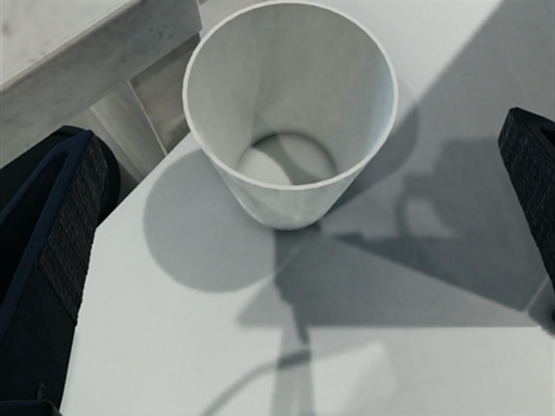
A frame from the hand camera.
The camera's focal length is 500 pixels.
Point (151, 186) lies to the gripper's left.
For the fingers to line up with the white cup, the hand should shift 6mm to the left.
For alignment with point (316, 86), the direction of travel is right.
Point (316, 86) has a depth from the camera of 229mm.
